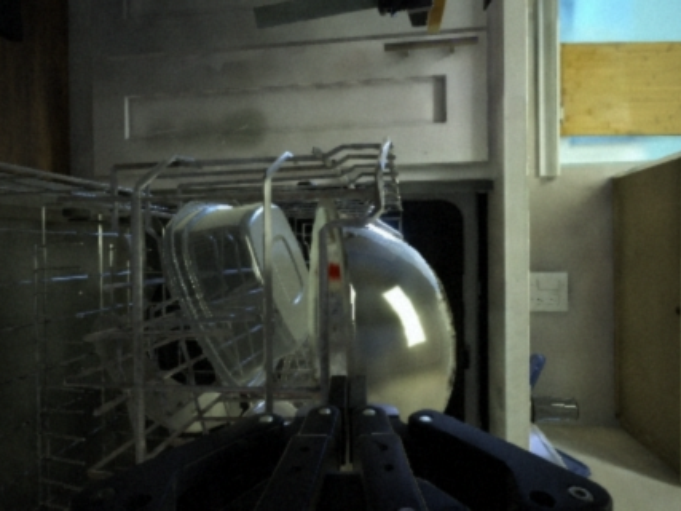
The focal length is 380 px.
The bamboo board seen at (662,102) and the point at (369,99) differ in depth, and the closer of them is the point at (369,99).
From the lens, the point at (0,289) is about 56 centimetres away.
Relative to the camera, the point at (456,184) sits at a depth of 67 centimetres.
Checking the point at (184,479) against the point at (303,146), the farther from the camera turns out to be the point at (303,146).
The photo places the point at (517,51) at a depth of 60 centimetres.
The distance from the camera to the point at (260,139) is 69 centimetres.
